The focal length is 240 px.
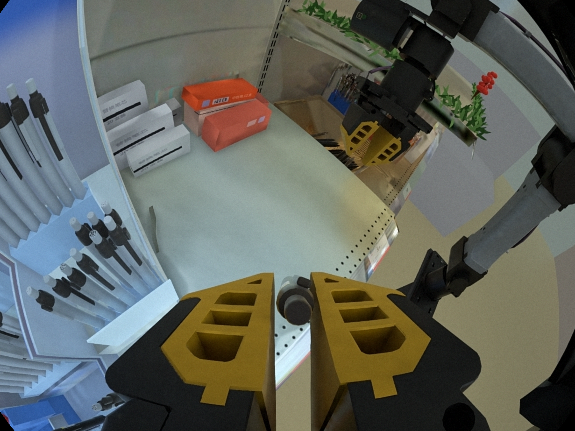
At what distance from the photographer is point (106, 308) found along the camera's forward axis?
0.523ft

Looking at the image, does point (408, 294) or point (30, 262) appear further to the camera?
point (408, 294)

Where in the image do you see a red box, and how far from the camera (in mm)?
(209,94), 425 mm

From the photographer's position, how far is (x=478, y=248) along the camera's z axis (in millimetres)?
308

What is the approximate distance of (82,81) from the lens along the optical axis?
0.432ft

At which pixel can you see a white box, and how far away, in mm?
(155, 152), 379 mm

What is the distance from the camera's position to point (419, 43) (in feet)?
0.642

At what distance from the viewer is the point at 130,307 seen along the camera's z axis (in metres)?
0.184

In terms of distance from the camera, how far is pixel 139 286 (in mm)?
178

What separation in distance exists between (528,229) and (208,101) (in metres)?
0.607

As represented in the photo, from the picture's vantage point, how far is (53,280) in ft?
0.307

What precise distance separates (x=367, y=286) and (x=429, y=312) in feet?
1.588

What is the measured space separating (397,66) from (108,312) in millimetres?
396

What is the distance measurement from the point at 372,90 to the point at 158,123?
358 mm

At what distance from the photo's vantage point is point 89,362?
0.552 ft

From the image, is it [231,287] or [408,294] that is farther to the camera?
[408,294]

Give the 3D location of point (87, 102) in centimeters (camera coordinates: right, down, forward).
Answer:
(-18.7, -10.5, 15.1)

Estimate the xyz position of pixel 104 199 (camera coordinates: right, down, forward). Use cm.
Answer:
(-19.3, -1.7, 20.2)

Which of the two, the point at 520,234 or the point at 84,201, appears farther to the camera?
the point at 520,234

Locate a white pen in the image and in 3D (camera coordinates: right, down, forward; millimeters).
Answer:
[58, 186], at (-166, -20, 117)
